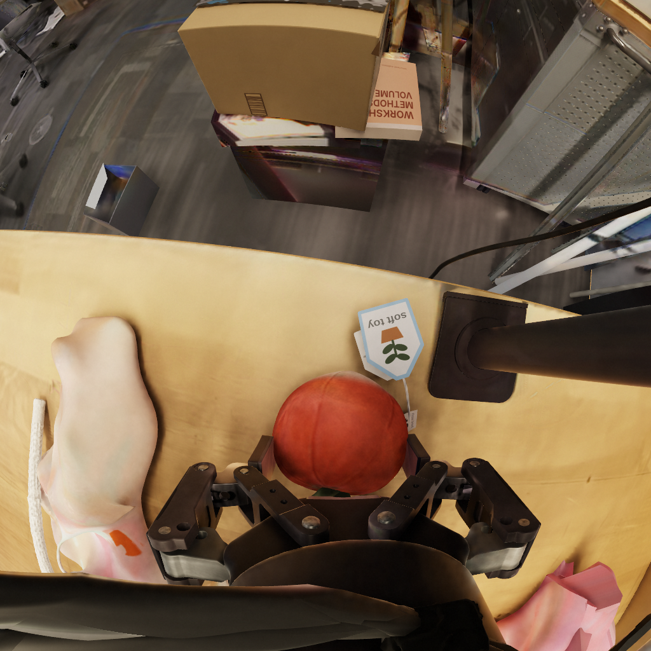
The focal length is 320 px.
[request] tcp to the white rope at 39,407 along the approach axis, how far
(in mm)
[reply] The white rope at 39,407: 18 millimetres.
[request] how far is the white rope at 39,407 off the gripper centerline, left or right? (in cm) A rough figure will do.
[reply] Roughly 28 centimetres left for the white rope at 39,407.
